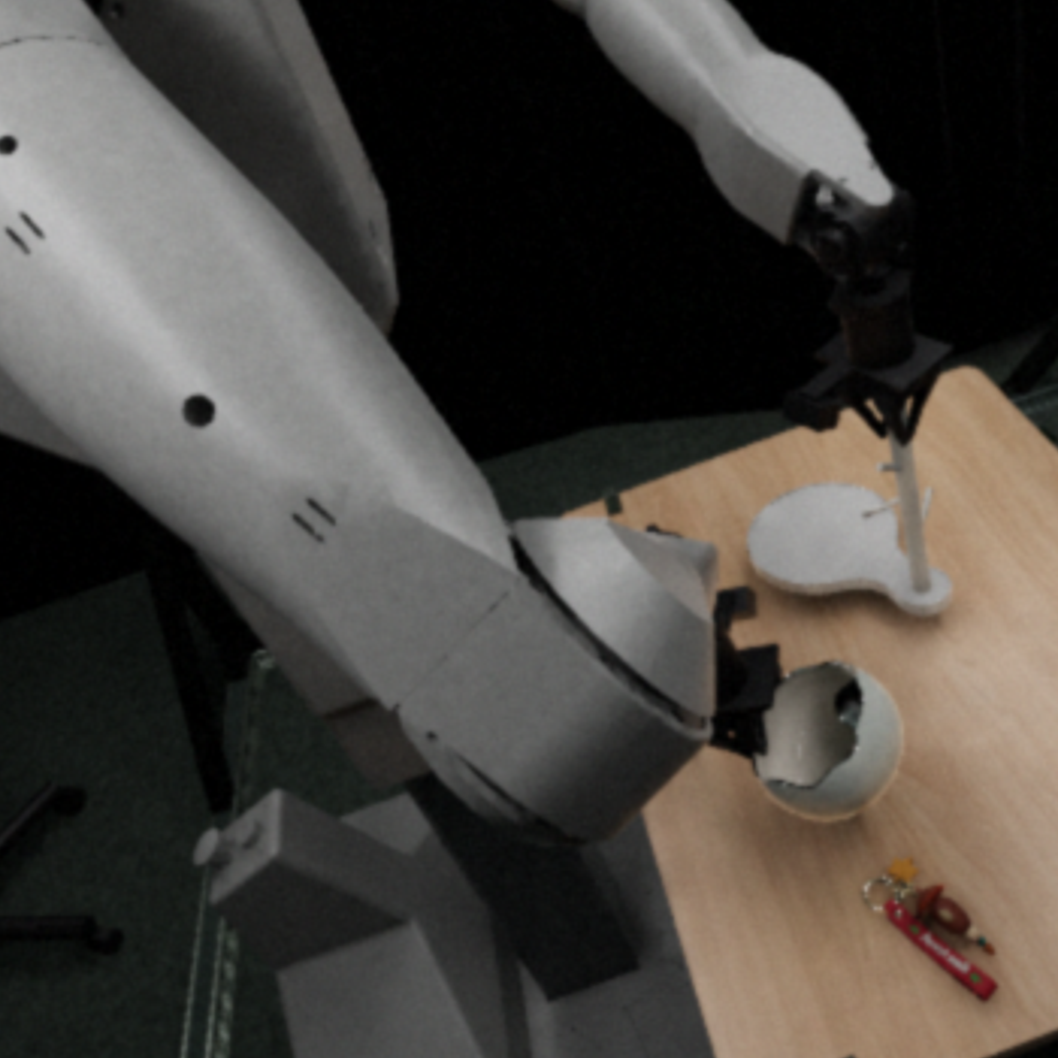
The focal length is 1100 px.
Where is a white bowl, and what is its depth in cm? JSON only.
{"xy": [814, 714], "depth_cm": 100.7}
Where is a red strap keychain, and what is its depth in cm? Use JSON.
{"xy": [935, 950], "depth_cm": 89.3}
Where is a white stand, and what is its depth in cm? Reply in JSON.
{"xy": [850, 530], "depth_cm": 122.8}
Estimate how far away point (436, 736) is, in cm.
36.8
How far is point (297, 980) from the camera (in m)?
1.21
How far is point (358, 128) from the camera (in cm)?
214.4
